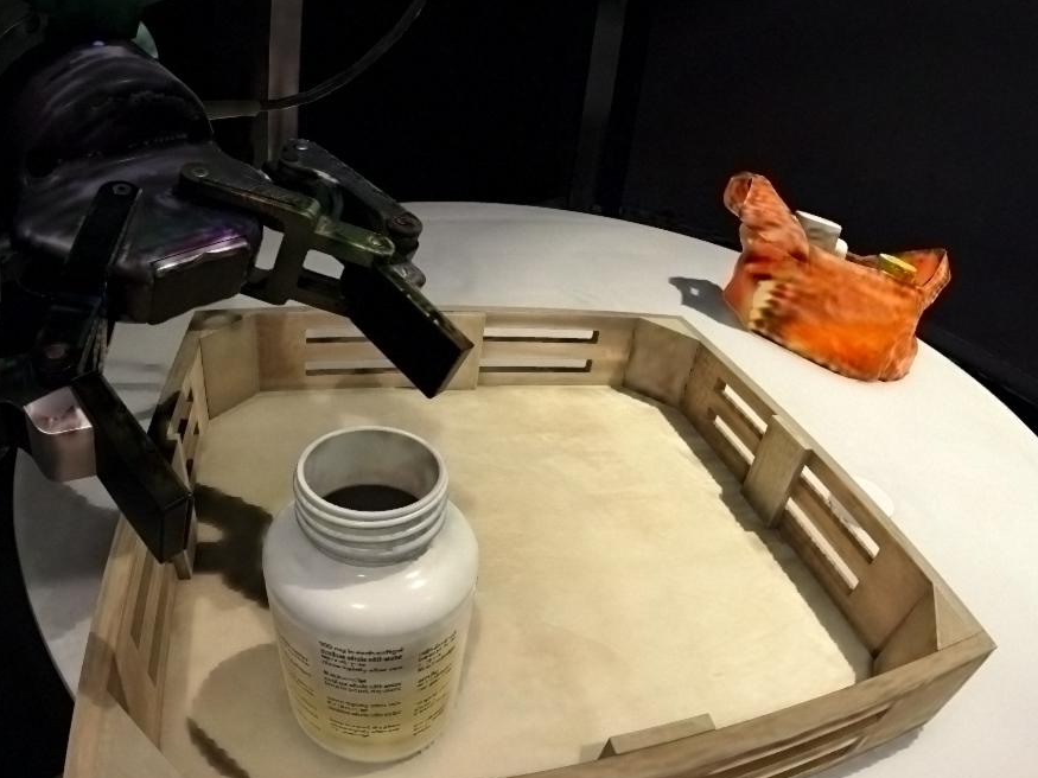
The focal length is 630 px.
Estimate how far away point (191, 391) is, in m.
0.270
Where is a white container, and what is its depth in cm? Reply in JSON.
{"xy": [356, 668], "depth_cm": 14.4}
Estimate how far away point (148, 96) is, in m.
0.139
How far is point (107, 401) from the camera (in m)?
0.108
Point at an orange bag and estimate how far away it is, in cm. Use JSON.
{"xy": [796, 310], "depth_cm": 50.0}
